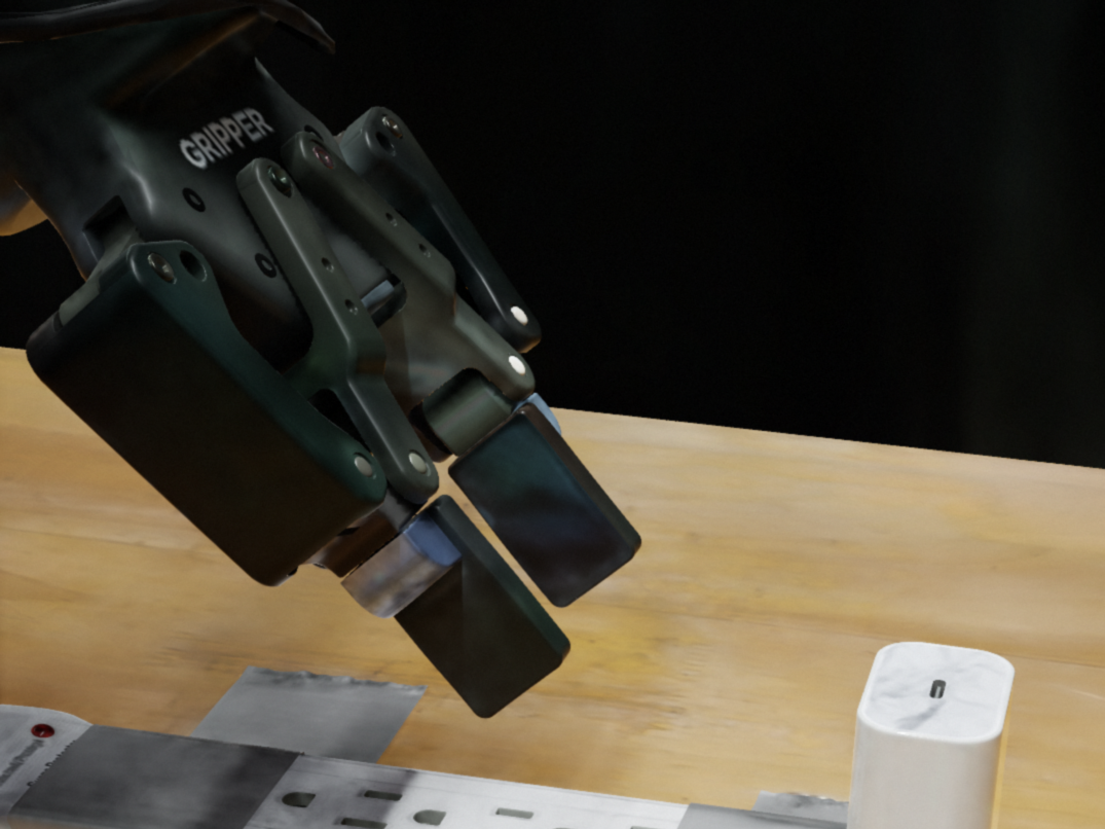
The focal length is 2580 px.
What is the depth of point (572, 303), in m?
0.864
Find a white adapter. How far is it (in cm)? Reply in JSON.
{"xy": [946, 757], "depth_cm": 47.3}
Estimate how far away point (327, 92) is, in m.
0.862
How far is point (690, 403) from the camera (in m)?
0.866
